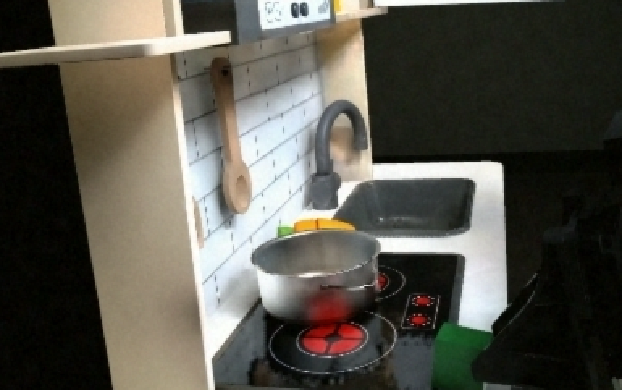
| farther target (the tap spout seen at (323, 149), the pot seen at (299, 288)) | the tap spout |
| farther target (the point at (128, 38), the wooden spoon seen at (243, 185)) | the wooden spoon seen at (243, 185) |
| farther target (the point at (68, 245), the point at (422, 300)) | the point at (68, 245) |
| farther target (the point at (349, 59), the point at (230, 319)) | the point at (349, 59) |
